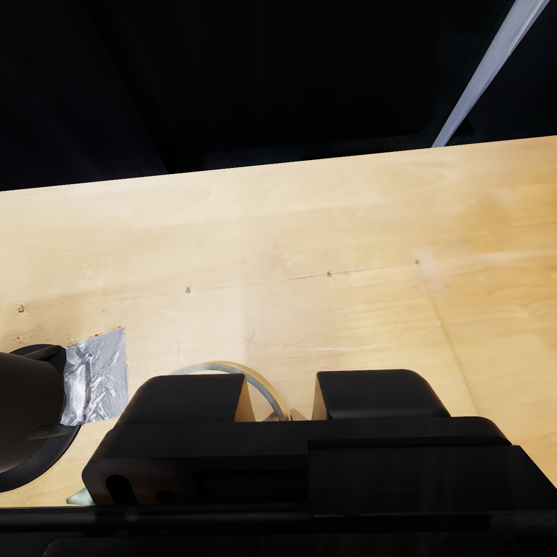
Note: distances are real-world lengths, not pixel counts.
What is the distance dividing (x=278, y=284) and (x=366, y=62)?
0.473 metres

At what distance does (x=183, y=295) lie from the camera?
9.83 inches

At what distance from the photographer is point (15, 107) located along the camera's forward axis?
457mm

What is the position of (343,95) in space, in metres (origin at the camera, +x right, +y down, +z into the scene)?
(0.128, -0.358, 0.523)

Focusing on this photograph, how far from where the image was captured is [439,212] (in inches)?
11.15

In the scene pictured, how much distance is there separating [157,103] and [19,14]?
21.4cm

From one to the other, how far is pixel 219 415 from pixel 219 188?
29.3 cm

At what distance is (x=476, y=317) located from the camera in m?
0.237

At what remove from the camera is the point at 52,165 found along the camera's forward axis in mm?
574

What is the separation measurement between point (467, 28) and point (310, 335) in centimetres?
54.4

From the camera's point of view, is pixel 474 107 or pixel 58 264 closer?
pixel 58 264

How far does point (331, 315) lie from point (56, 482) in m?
0.242

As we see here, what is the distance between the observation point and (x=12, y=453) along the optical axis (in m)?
0.174

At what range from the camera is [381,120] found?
558 mm

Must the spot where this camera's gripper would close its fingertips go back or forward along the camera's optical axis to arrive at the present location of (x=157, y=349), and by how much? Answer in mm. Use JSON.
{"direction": "forward", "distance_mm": 80}

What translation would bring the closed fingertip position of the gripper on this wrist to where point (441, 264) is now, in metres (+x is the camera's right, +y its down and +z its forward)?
(0.155, -0.090, 0.108)

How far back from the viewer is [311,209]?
0.943 feet

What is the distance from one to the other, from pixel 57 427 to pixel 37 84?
19.99 inches

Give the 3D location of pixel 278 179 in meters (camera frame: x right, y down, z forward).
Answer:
(0.000, -0.113, 0.305)

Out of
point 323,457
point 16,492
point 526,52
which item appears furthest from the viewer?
point 526,52

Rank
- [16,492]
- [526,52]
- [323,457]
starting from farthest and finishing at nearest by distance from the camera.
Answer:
[526,52] → [16,492] → [323,457]

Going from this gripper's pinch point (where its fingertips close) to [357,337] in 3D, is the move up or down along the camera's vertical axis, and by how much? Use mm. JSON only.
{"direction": "up", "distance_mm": 26}

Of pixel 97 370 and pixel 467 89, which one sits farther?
pixel 467 89

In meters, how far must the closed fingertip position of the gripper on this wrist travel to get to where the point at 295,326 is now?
0.094

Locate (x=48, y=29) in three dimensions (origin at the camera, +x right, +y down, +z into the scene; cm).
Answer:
(-30.4, -33.0, 35.3)

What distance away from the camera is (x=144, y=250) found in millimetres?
270

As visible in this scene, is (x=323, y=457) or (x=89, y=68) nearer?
(x=323, y=457)
